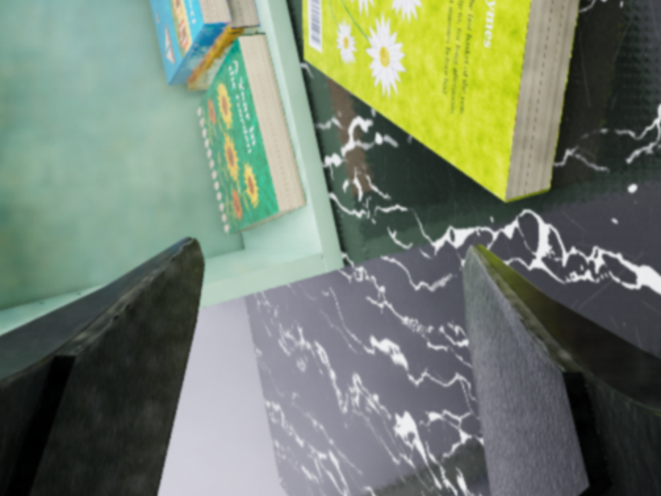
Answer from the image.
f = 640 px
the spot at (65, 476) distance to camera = 9 cm
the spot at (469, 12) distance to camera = 22 cm
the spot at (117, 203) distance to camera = 64 cm
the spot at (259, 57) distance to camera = 46 cm
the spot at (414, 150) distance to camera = 33 cm
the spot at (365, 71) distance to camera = 31 cm
